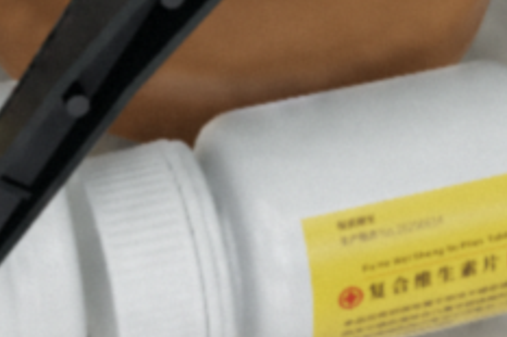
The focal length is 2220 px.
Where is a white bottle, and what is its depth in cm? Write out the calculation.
Pixel: (347, 172)
Opposite edges: (350, 87), (407, 336)
Size in pixels = √((407 − 350)² + (336 − 87)²) = 255 px
True size ≈ 3.5 cm
Depth = focal length × true size / size in pixels = 2220 × 3.5 / 255 = 30.5 cm
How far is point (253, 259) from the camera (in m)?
0.293
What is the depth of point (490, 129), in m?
0.305
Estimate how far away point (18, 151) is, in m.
0.253
